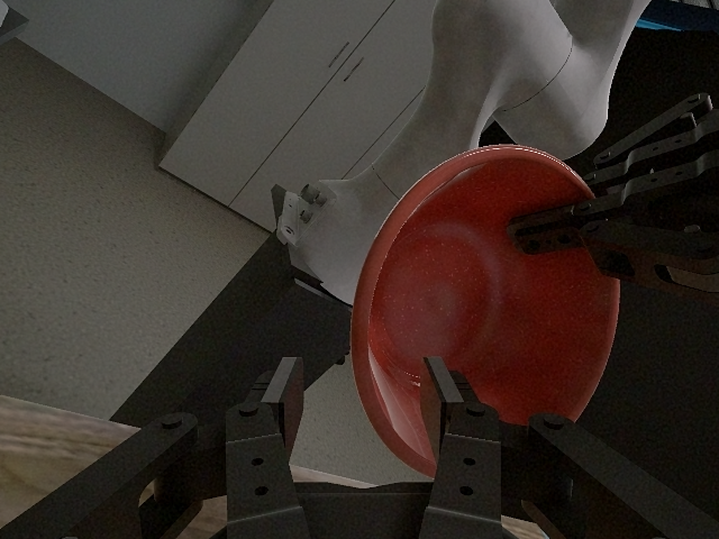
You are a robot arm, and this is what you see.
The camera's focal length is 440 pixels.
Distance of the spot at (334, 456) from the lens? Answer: 1692 mm
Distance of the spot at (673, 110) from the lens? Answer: 227 mm
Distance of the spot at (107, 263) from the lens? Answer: 1559 mm
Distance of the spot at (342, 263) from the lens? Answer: 537 mm
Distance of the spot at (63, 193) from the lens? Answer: 1647 mm
